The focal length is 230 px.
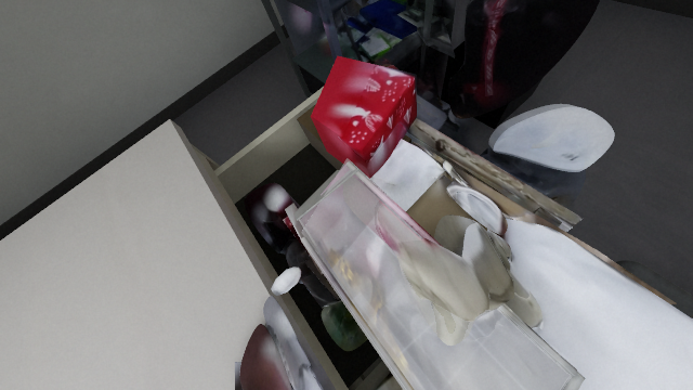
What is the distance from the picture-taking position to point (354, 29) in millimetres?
1143

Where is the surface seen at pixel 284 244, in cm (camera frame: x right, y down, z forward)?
(-8.8, 7.0, 32.5)

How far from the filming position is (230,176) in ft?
1.402

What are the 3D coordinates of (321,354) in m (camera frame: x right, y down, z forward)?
(-0.025, 0.155, 0.223)

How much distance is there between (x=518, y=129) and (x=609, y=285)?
1.848 ft

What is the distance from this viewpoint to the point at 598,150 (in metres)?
0.539

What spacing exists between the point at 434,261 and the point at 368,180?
0.093 metres

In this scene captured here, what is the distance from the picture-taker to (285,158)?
0.488 meters

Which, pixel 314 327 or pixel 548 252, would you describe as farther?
pixel 314 327

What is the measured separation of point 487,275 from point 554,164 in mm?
630

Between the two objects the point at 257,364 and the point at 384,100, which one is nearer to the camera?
the point at 257,364

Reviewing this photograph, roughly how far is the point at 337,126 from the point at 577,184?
2.518 ft

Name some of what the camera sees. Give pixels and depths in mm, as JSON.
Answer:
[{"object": "grey cloth", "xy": [467, 291], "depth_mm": 152}, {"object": "clear plastic box", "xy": [489, 365], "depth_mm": 145}]

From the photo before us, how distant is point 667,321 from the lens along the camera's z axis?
16.3cm

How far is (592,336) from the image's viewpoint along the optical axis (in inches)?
6.92

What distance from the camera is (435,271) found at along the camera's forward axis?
160 millimetres

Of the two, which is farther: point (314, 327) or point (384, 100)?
point (314, 327)

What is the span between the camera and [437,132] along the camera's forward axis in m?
0.351
